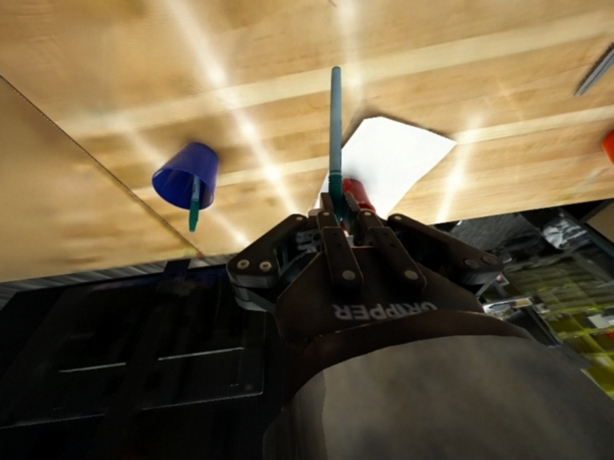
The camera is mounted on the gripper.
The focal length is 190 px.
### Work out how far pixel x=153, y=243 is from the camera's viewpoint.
Roughly 0.528m

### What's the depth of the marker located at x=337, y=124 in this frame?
Roughly 0.156m

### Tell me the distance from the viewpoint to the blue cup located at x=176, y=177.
Roughly 0.319m

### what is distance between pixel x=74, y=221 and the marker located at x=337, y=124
Roughly 0.646m

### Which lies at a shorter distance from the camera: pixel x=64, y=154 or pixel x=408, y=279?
Pixel x=408, y=279

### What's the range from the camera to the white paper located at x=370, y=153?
Roughly 0.357m

